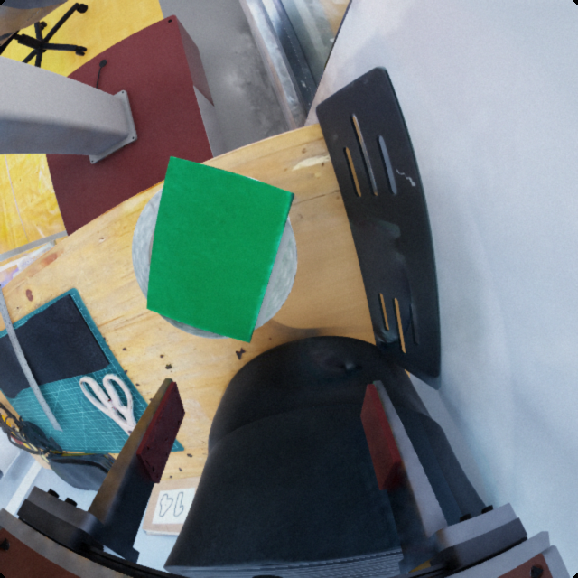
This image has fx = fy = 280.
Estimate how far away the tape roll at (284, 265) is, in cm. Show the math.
True size ≈ 1.5 cm
Edge pixels: (271, 271), (295, 278)
Size in the image = sqrt((295 - 271)^2 + (278 - 271)^2) = 25 px
Depth = focal length * true size / size in the image = 280 * 1.5 / 25 = 16.8 cm
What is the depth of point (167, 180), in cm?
14.3
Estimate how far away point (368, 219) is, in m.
0.226
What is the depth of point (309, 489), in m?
0.130
